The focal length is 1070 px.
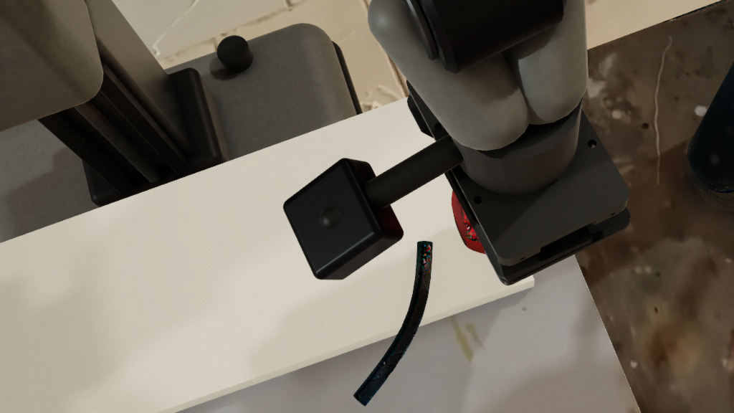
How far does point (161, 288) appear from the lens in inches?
26.05

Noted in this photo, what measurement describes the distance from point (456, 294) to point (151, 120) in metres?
0.55

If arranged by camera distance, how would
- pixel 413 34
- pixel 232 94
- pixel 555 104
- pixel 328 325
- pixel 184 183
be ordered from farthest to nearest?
pixel 232 94, pixel 184 183, pixel 328 325, pixel 555 104, pixel 413 34

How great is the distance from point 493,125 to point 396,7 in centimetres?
6.3

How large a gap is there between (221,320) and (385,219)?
0.696 ft

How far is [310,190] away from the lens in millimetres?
484

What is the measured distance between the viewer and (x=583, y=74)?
42.6 cm

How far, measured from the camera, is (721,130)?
24.75 inches

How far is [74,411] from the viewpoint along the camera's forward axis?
64.6cm

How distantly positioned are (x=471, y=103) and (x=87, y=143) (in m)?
0.75

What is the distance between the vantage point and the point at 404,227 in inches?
25.66

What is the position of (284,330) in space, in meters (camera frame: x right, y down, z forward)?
(-0.049, 0.075, 0.643)

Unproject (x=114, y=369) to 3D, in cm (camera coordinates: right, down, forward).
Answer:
(-15.3, 9.9, 65.0)

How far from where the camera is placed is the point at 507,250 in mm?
472

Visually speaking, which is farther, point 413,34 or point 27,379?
point 27,379

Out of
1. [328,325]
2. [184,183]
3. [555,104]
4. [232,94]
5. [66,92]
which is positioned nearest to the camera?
[555,104]

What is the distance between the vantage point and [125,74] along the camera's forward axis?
3.310ft

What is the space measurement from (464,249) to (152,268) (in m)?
0.19

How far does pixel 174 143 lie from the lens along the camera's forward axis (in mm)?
1170

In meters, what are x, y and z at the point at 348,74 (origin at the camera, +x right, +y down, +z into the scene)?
(-0.025, -0.175, 1.425)

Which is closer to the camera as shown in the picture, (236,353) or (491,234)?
(491,234)

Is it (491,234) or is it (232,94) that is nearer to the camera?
(491,234)

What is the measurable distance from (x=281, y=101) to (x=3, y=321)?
27.04 inches
